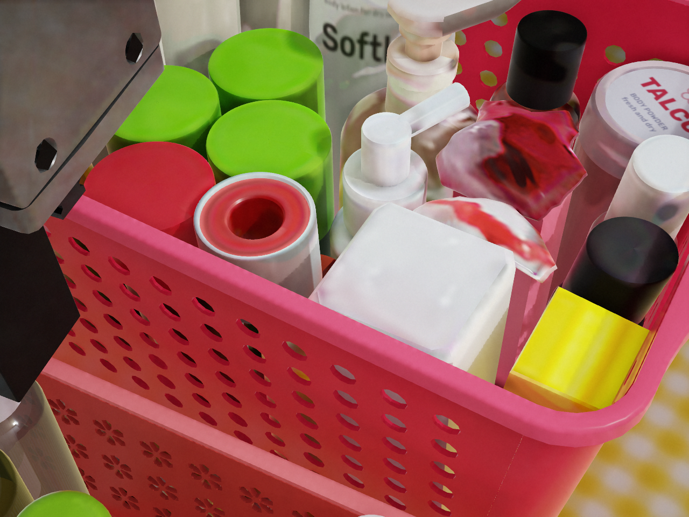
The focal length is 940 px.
the surface at 19,75 distance to camera = 13.3 centimeters.
the surface at 449,233 camera range = 26.2 centimeters.
more distant of the surface at 661,215 / the surface at 82,110 = The surface at 661,215.
lens-to-surface at 678,189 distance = 27.7 centimeters.
the surface at 449,163 z-depth = 28.9 centimeters.
the surface at 453,177 depth estimate = 28.9 centimeters.
